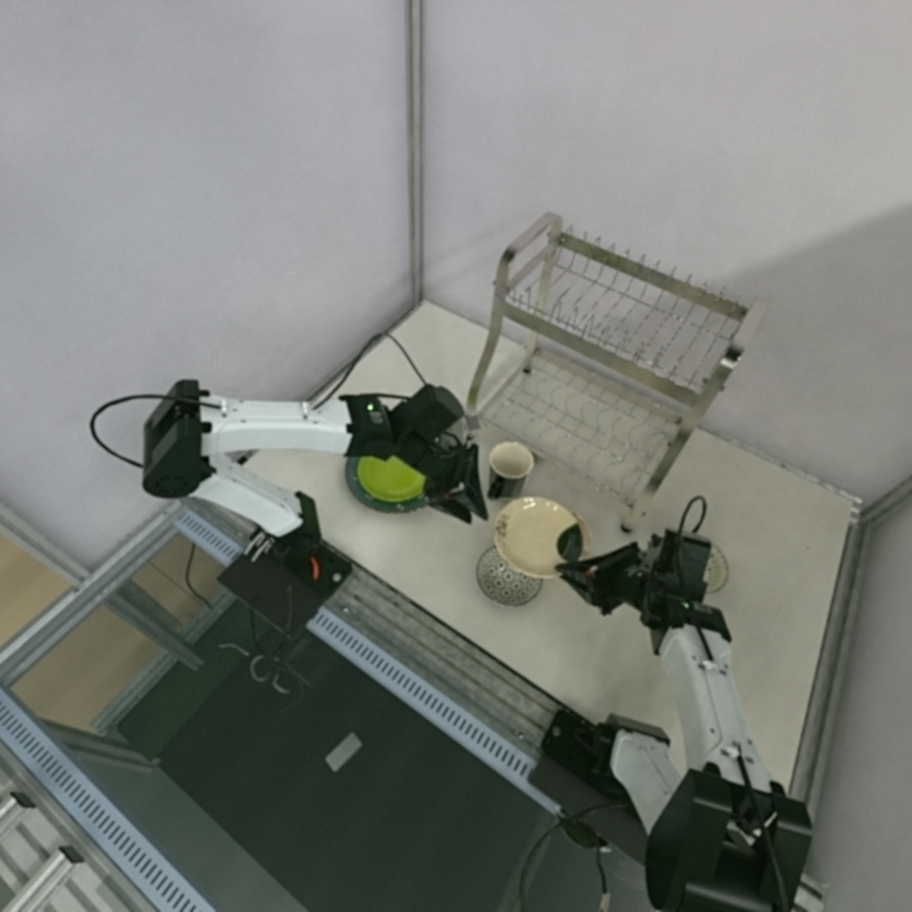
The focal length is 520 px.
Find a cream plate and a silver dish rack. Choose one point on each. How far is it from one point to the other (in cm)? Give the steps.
Cream plate: pixel (528, 545), depth ~ 87.3 cm
Silver dish rack: pixel (700, 298), depth ~ 92.4 cm
Gap in the image plane ~ 52.8 cm
Depth gap = 92.4 - 87.3 = 5.1 cm
Straight-line distance = sqrt(gap in the image plane**2 + depth gap**2) = sqrt(52.8**2 + 5.1**2) = 53.0 cm
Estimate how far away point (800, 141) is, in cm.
79.8
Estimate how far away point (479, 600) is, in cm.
94.9
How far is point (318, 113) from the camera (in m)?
0.91
